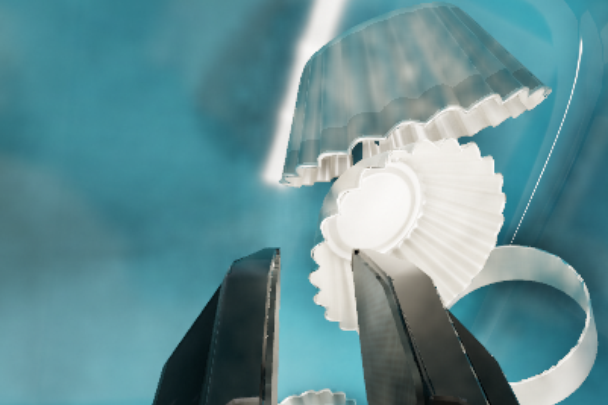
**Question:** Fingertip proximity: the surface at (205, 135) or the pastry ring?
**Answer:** The surface at (205, 135).

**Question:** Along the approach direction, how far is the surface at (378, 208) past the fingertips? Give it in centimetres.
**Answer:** 2.3 cm.

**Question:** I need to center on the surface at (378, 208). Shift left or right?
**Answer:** Right.

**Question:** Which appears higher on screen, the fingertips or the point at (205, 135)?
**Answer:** The point at (205, 135).

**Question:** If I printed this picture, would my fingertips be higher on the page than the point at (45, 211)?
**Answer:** No.

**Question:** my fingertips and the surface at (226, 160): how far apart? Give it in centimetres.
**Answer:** 3.0 cm.

